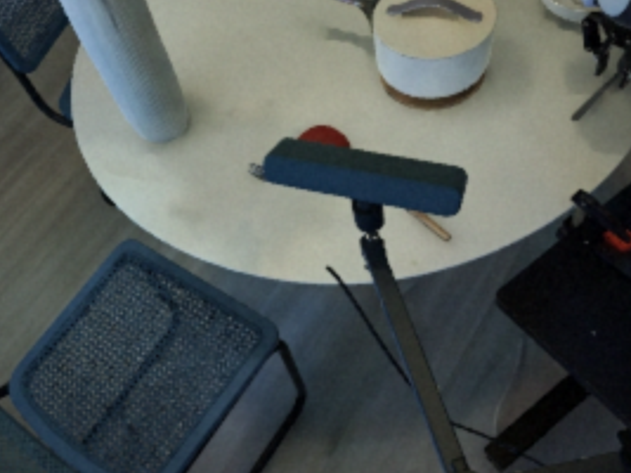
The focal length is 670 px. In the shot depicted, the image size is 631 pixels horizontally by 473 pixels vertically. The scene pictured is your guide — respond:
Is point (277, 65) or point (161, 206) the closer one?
point (161, 206)

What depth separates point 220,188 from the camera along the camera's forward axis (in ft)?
3.735

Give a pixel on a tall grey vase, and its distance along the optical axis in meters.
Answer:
(124, 13), 0.944 meters

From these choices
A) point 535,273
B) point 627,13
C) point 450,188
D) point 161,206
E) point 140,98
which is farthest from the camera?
point 161,206

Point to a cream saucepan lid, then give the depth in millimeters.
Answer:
[414,20], 1105 millimeters

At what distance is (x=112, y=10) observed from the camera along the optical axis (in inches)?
36.51

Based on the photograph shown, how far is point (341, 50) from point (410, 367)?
83.1 cm

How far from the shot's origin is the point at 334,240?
1055 millimetres

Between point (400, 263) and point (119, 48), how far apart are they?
0.531m

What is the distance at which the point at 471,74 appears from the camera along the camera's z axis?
3.655ft

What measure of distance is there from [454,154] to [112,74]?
0.567m

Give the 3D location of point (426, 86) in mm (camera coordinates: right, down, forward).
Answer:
(183, -250, 1115)

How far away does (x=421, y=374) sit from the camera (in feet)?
1.900

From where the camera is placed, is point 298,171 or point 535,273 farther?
point 535,273

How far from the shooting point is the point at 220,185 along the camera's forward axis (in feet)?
3.743

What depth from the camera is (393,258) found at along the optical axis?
102.5 centimetres

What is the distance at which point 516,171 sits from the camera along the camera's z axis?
107.8 cm

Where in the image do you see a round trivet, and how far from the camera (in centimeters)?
[414,100], 116.8 centimeters

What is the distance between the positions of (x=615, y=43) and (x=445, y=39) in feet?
0.852

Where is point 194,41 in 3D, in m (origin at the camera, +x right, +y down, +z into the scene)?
(-0.247, -0.398, 1.341)

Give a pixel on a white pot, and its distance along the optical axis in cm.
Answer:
[393, 65], 110.9 cm
